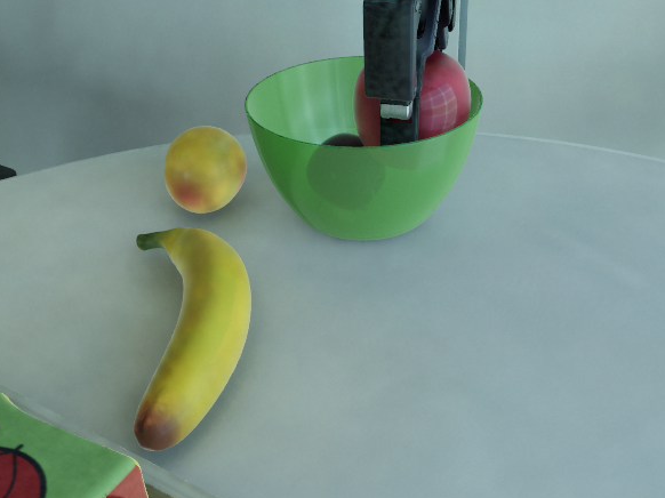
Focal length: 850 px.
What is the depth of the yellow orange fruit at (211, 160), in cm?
57.6
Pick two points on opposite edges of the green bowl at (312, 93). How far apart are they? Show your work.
True size ≈ 13.3 cm
Edges: (249, 126), (461, 170)
Size in the image = √((461 - 249)² + (170 - 126)²) = 217 px
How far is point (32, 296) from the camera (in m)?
0.519
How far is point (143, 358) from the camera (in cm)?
46.4
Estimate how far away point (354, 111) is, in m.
0.536
